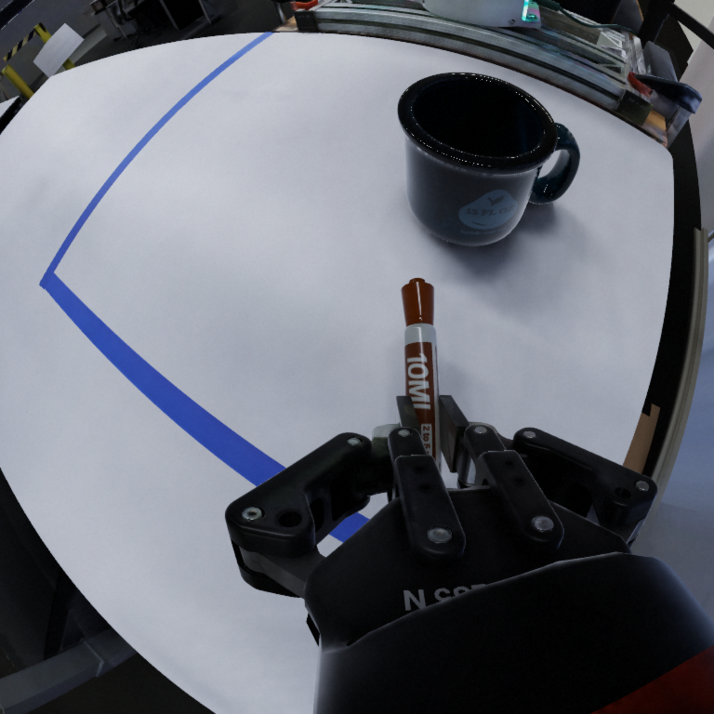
measured depth of the dark blue mug at 470,151 (millimeters): 248
the point at 266,384 camera depth (millimeters): 244
sensor-to-point at 72,390 distance (millimeters): 270
depth at the point at 434,360 (millimeters): 169
the point at 22,440 depth value (millimeters): 268
distance from the dark blue mug at 470,151 to the point at 22,440 (millimeters): 558
closer: the point at 391,204 or the point at 604,417: point at 604,417
the point at 85,166 camera distance (millimeters): 365
